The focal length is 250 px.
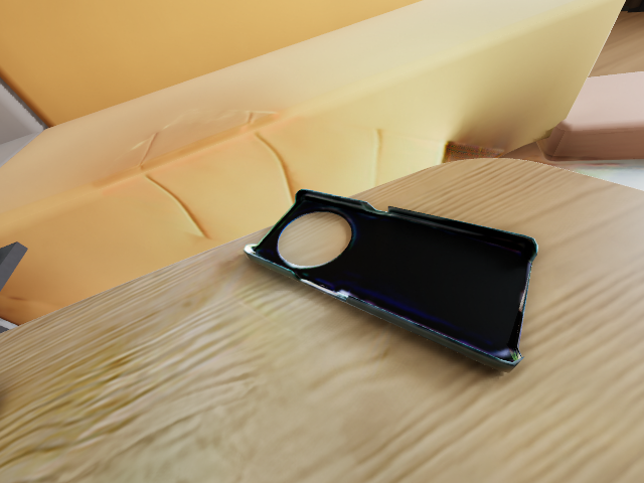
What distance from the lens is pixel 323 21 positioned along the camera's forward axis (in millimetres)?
902

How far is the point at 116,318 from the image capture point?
0.174 metres

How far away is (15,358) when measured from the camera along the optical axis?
0.168 metres

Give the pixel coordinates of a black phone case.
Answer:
(421,281)

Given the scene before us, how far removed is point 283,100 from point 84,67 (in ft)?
2.355

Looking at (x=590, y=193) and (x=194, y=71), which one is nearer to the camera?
(x=590, y=193)

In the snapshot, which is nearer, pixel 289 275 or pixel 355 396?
pixel 355 396

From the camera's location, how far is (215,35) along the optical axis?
2.663 ft

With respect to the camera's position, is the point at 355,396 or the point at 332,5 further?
the point at 332,5

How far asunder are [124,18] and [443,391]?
1.106 m

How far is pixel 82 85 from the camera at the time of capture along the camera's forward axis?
2.491ft

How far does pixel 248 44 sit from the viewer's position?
85.8cm

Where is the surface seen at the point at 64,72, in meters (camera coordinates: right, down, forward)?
(-0.750, -0.490, 0.730)

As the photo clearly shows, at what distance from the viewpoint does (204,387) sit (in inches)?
5.14

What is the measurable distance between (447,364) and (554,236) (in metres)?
0.104

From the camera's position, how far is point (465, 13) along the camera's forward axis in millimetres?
672

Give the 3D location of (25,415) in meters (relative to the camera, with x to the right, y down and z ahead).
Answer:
(-0.166, 0.097, 0.140)

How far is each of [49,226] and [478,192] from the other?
1.928ft
